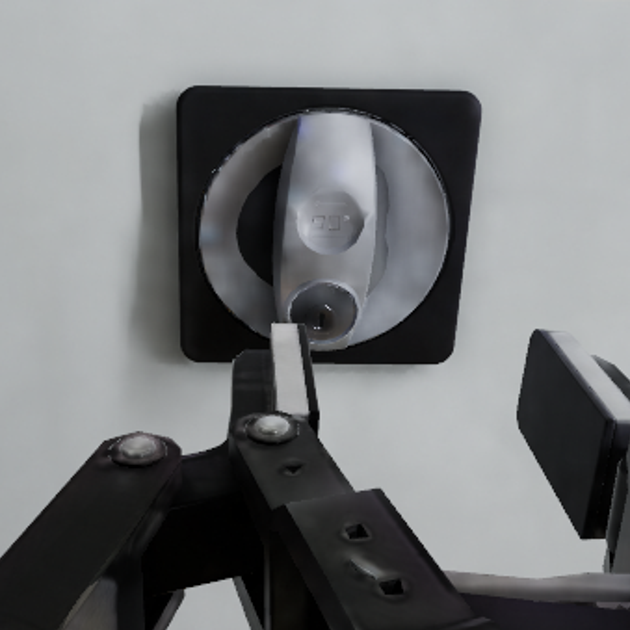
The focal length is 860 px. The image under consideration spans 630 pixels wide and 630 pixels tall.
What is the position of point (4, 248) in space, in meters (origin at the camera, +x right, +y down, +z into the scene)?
(-0.094, -0.020, 0.254)

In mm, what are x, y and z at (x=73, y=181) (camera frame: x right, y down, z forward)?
(-71, -39, 248)

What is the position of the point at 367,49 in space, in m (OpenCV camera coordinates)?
(0.014, -0.074, 0.240)

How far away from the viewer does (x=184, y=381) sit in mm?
278

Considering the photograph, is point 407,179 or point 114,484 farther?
point 407,179

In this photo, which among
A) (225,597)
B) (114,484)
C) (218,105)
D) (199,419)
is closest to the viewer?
(114,484)

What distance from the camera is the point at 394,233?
0.859 ft

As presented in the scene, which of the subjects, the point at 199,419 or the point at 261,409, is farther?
the point at 199,419

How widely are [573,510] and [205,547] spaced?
0.064 metres

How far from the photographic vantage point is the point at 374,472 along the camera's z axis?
29.8 cm

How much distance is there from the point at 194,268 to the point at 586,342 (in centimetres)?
12.9

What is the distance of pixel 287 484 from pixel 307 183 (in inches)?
5.60

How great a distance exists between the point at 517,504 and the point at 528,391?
0.153 m

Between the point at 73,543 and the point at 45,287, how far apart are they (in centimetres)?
17.6

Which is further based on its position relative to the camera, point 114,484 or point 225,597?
point 225,597

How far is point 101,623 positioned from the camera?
3.73 inches

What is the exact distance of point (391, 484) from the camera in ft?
0.985

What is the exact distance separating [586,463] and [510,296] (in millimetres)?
139

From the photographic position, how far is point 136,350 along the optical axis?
0.891ft

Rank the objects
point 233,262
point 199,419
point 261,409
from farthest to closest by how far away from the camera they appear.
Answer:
point 199,419
point 233,262
point 261,409

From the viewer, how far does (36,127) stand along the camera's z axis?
9.46 inches

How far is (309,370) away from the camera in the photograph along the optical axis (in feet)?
0.469

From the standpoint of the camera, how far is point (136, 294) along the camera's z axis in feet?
0.865
